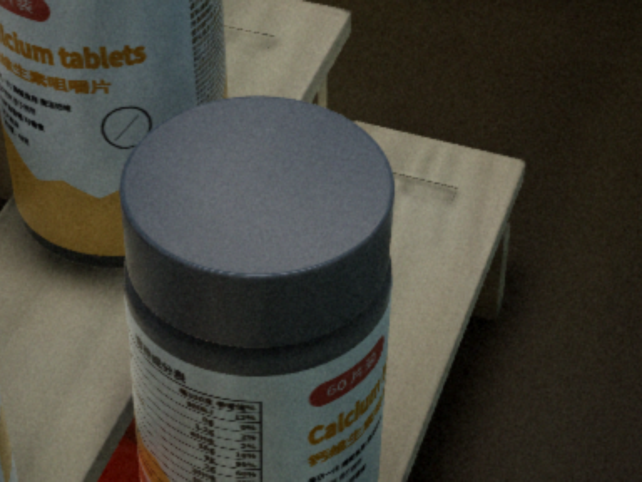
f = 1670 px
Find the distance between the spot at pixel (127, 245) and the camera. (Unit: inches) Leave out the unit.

12.3

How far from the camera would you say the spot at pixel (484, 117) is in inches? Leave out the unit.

22.2

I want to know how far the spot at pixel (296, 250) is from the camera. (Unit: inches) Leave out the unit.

11.8

